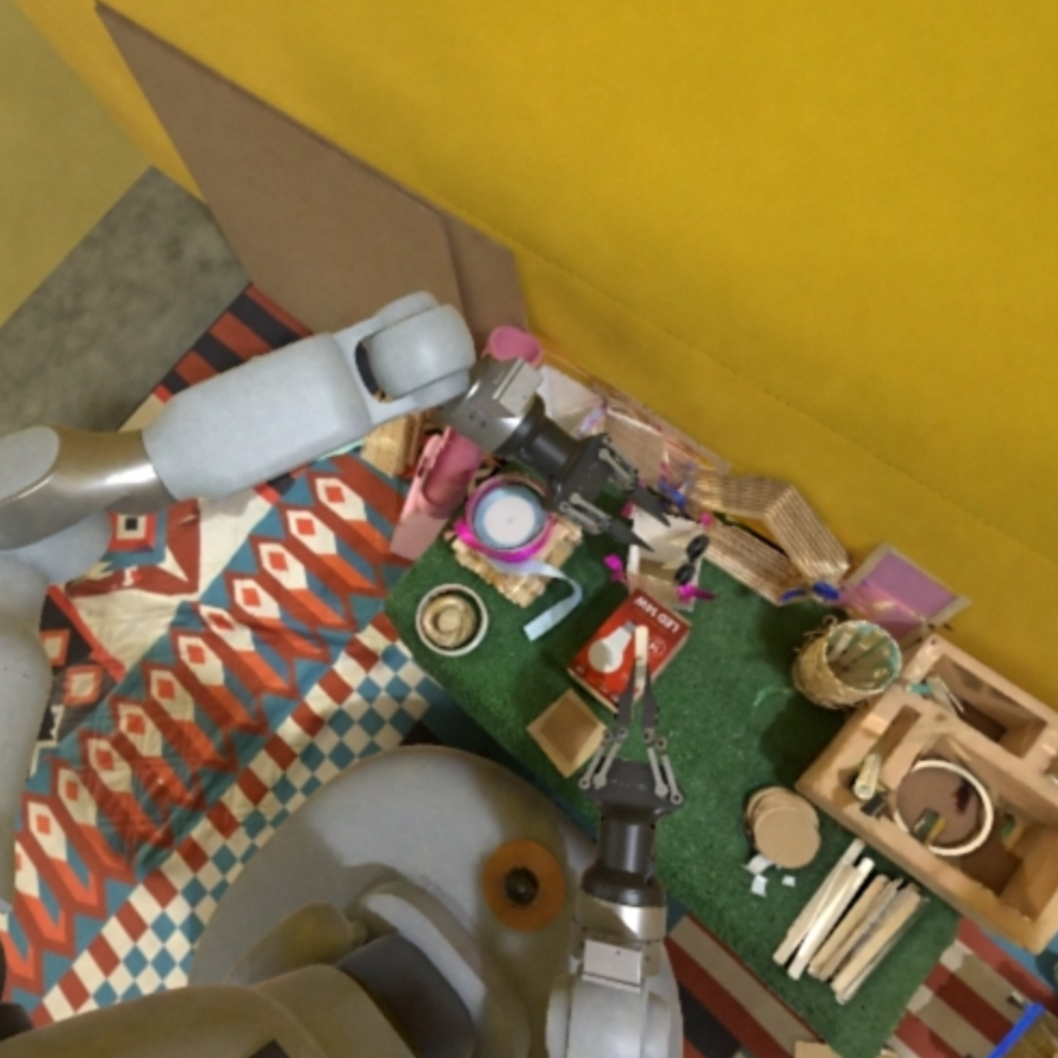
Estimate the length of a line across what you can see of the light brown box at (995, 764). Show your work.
True size ≈ 19.7 cm
Endpoints: (912, 876), (1042, 703)
Apparent size = sqrt((1042 - 912)^2 + (876 - 703)^2) = 216 px
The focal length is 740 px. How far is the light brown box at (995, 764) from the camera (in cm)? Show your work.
Distance = focal length * true size / apparent size = 740 * 19.7 / 216 = 67.5 cm
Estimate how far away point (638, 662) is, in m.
0.68
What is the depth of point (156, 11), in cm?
91.6
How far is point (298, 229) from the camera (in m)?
1.12
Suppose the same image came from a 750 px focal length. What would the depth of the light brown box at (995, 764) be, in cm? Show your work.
Distance = focal length * true size / apparent size = 750 * 19.7 / 216 = 68.4 cm
